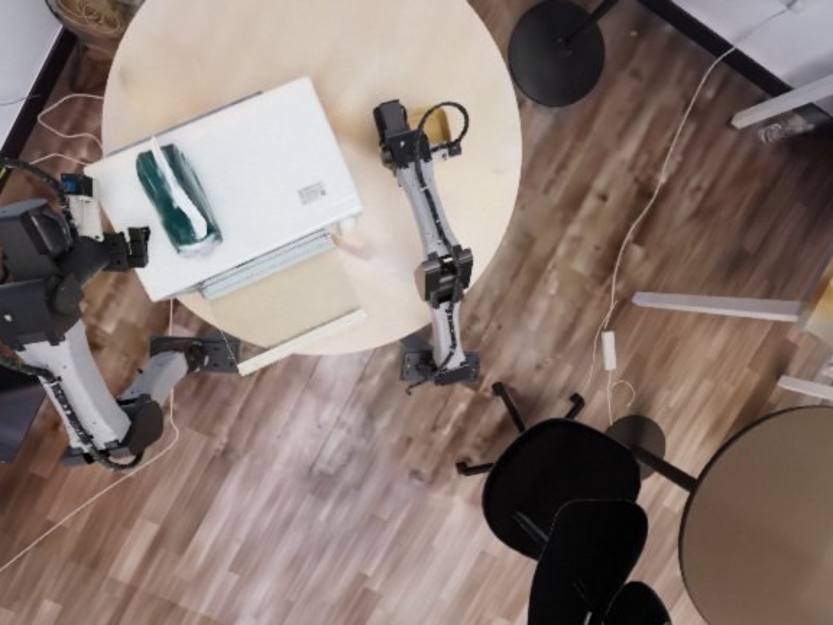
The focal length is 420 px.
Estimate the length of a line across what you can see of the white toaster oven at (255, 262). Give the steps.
Physical size ≈ 52.9 cm
Opposite edges: (193, 117), (294, 351)
Size in the image = √((294 - 193)² + (351 - 117)²) = 255 px
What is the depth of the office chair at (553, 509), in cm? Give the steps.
Physical size ≈ 57.4 cm
Opposite edges: (487, 523), (639, 492)
Size in the image = √((639 - 487)² + (523 - 492)²) = 155 px
Depth = focal length · physical size / size in the image = 420 · 57.4 / 155 = 155.5 cm
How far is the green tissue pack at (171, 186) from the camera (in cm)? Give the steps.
Physical size ≈ 18.6 cm
Opposite edges: (150, 145), (205, 252)
Size in the image = √((205 - 150)² + (252 - 145)²) = 120 px
Depth = focal length · physical size / size in the image = 420 · 18.6 / 120 = 65.1 cm
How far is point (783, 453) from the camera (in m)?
1.25
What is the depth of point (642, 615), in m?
0.84
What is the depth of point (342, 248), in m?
1.06
